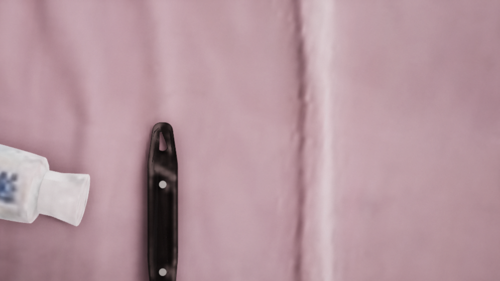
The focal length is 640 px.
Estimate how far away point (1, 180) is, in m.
0.315
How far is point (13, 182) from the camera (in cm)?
31.4
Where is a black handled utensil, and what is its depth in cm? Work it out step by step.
Location: (168, 173)
Edge pixels: (147, 241), (178, 241)
Size in the image = 178 - 147 = 31 px
Actual size ≈ 1.6 cm
Depth = focal length · actual size / size in the image = 640 · 1.6 / 31 = 33.0 cm
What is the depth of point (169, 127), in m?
0.336
